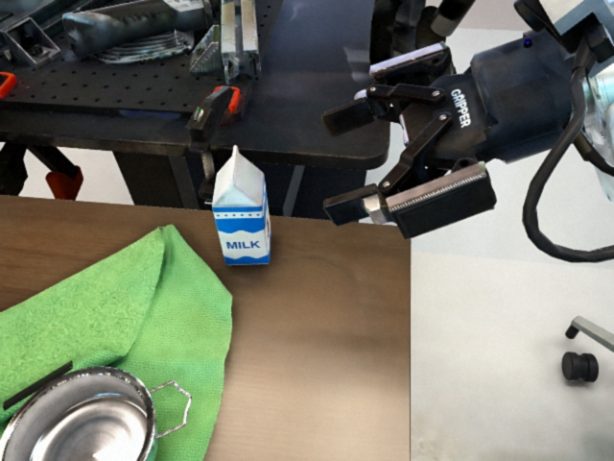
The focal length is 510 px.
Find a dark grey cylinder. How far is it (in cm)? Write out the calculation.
Position in the image: (141, 23)
Edges: (69, 44), (212, 19)
Size in pixels = √((212 − 69)² + (44 − 19)²) = 145 px
Real size ≈ 16.8 cm
Distance from the camera = focal length × real size ÷ size in pixels = 510 × 16.8 ÷ 145 = 59.1 cm
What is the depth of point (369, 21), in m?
0.68
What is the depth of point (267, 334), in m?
0.41
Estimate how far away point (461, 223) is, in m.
1.44
